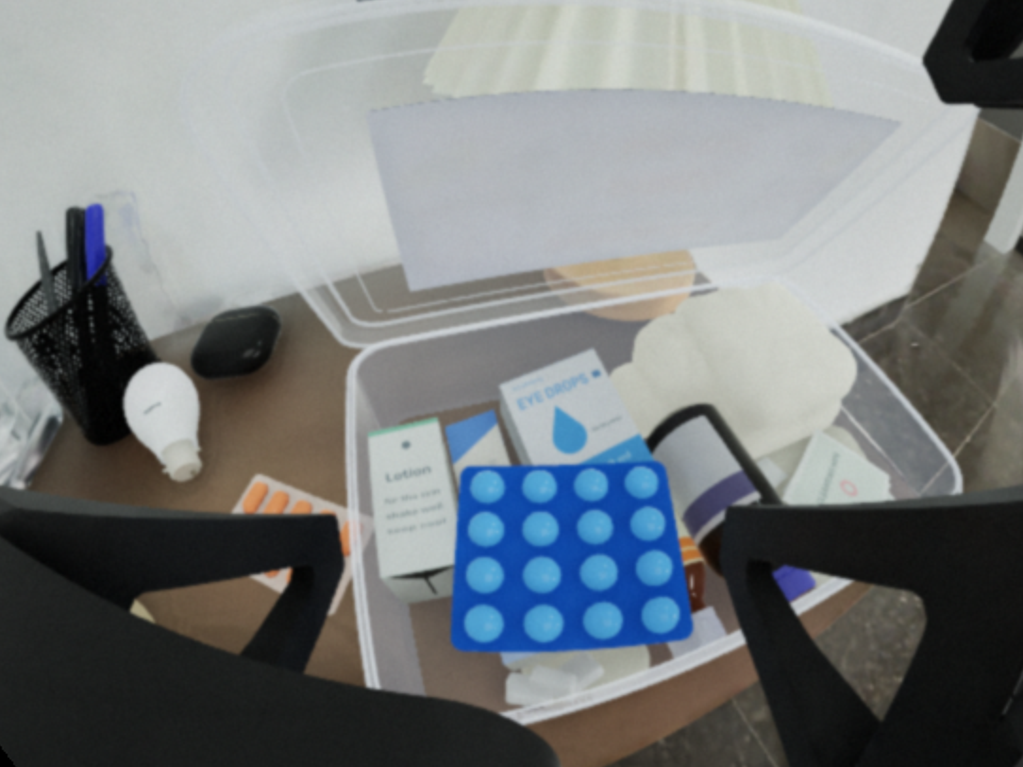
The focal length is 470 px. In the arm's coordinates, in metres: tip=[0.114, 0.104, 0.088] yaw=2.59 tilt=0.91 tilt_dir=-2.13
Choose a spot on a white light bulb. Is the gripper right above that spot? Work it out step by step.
White light bulb: pixel (172, 422)
Going straight down, the gripper lands at: (532, 608)
Error right in the picture ≈ -0.182 m
Error up in the picture ≈ 0.064 m
Picture right, in the arm's axes = (cos(yaw), sin(yaw)) = (cos(2.59), sin(2.59)) = (-0.852, 0.524)
Picture up, in the arm's axes = (-sin(yaw), cos(yaw)) = (-0.524, -0.852)
Move = error right * picture right + error up * picture up = -0.182 * (-0.852, 0.524) + 0.064 * (-0.524, -0.852) = (0.122, -0.150) m
New position = tip + move = (0.114, 0.104) + (0.122, -0.150) = (0.236, -0.046) m
Length of the move = sqrt(0.122^2 + (-0.150)^2) = 0.193 m
Lined up (within 0.02 m)? 0.193 >= 0.02, so no
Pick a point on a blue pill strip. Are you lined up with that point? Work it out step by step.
Blue pill strip: pixel (597, 573)
Going straight down, the gripper lands at: (532, 608)
Error right in the picture ≈ 0.019 m
Error up in the picture ≈ 0.011 m
Picture right, in the arm's axes = (cos(yaw), sin(yaw)) = (cos(2.59), sin(2.59)) = (-0.852, 0.524)
Picture up, in the arm's axes = (-sin(yaw), cos(yaw)) = (-0.524, -0.852)
Move = error right * picture right + error up * picture up = 0.019 * (-0.852, 0.524) + 0.011 * (-0.524, -0.852) = (-0.022, 0.001) m
New position = tip + move = (0.114, 0.104) + (-0.022, 0.001) = (0.092, 0.105) m
Length of the move = sqrt((-0.022)^2 + 0.001^2) = 0.022 m
Lined up (within 0.02 m)? 0.022 >= 0.02, so no
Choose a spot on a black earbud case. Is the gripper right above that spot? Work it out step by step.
Black earbud case: pixel (255, 335)
Going straight down, the gripper lands at: (532, 608)
Error right in the picture ≈ -0.168 m
Error up in the picture ≈ 0.139 m
Picture right, in the arm's axes = (cos(yaw), sin(yaw)) = (cos(2.59), sin(2.59)) = (-0.852, 0.524)
Picture up, in the arm's axes = (-sin(yaw), cos(yaw)) = (-0.524, -0.852)
Move = error right * picture right + error up * picture up = -0.168 * (-0.852, 0.524) + 0.139 * (-0.524, -0.852) = (0.070, -0.206) m
New position = tip + move = (0.114, 0.104) + (0.070, -0.206) = (0.184, -0.102) m
Length of the move = sqrt(0.070^2 + (-0.206)^2) = 0.218 m
Lined up (within 0.02 m)? 0.218 >= 0.02, so no
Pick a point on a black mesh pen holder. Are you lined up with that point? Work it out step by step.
Black mesh pen holder: pixel (116, 433)
Going straight down, the gripper lands at: (532, 608)
Error right in the picture ≈ -0.256 m
Error up in the picture ≈ 0.065 m
Picture right, in the arm's axes = (cos(yaw), sin(yaw)) = (cos(2.59), sin(2.59)) = (-0.852, 0.524)
Picture up, in the arm's axes = (-sin(yaw), cos(yaw)) = (-0.524, -0.852)
Move = error right * picture right + error up * picture up = -0.256 * (-0.852, 0.524) + 0.065 * (-0.524, -0.852) = (0.184, -0.190) m
New position = tip + move = (0.114, 0.104) + (0.184, -0.190) = (0.298, -0.086) m
Length of the move = sqrt(0.184^2 + (-0.190)^2) = 0.264 m
Lined up (within 0.02 m)? 0.264 >= 0.02, so no
